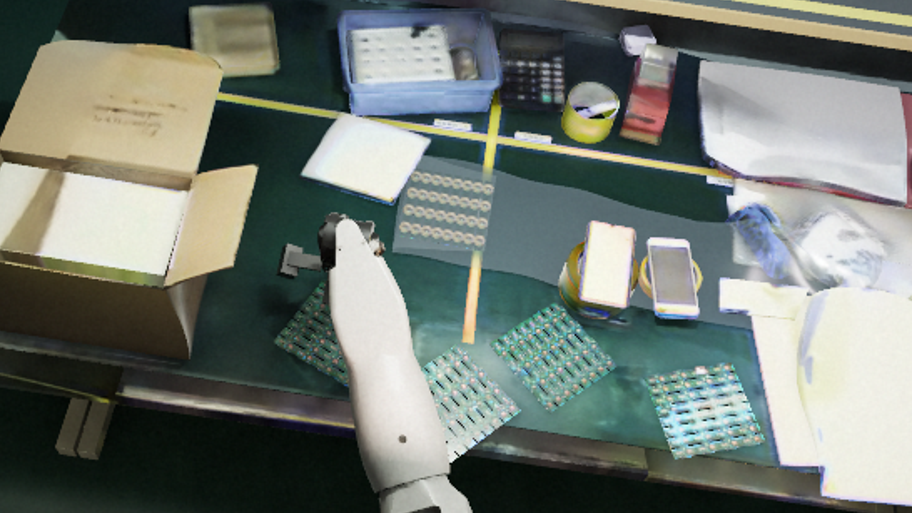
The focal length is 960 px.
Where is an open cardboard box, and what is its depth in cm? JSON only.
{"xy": [154, 141], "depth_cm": 129.7}
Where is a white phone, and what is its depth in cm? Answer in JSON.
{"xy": [672, 293], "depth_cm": 143.8}
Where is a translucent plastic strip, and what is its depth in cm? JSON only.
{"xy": [476, 223], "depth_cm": 149.9}
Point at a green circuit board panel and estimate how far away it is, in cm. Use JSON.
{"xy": [451, 416], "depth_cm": 134.8}
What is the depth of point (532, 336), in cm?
141.5
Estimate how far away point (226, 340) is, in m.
1.389
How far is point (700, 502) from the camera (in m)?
2.151
